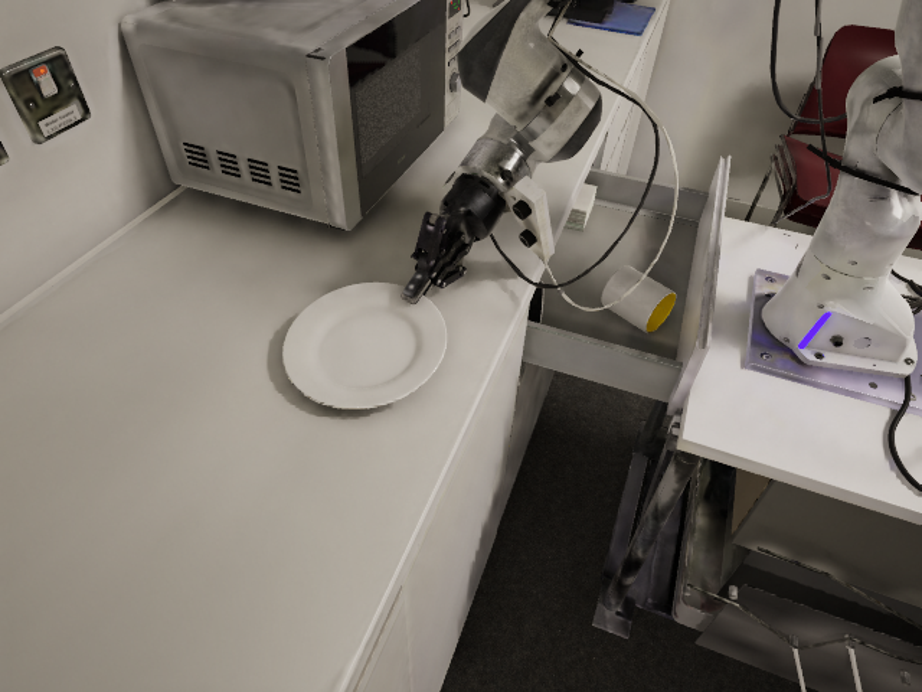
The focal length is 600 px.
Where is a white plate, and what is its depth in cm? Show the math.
Position in the image: (336, 346)
Edge pixels: (282, 346), (446, 346)
Size in the image = 446 − 282 = 164 px
Actual size ≈ 18.8 cm
Depth = focal length × actual size / size in the image = 600 × 18.8 / 164 = 68.8 cm
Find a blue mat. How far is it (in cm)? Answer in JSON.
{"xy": [634, 13], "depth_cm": 166.8}
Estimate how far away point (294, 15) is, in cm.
79.1
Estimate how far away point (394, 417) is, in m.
0.648
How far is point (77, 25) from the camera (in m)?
0.722
